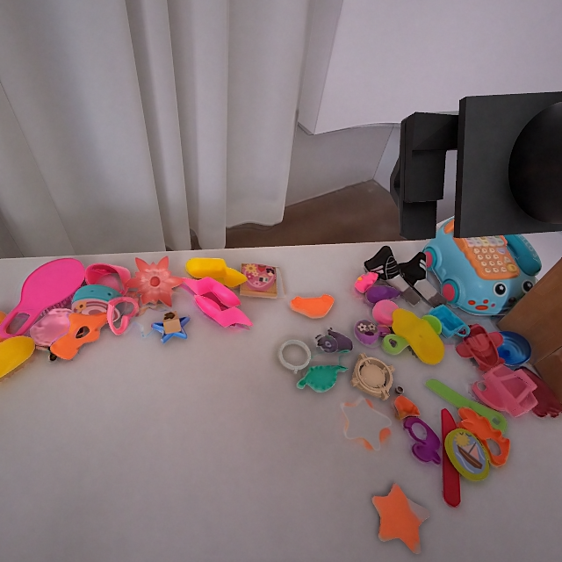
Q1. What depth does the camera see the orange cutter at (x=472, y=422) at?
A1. It's roughly 0.427m from the lens.

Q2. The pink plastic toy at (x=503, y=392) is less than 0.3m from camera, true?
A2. No

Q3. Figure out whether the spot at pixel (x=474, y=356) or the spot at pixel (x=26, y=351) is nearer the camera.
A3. The spot at pixel (x=26, y=351), it seems.

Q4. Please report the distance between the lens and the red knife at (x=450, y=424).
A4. Depth: 0.425m.

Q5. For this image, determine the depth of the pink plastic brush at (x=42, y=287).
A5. Approximately 0.451m.

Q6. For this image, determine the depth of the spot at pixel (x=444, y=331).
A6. I'd estimate 0.516m.

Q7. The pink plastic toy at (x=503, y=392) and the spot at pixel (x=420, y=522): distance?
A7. That's roughly 0.208m.

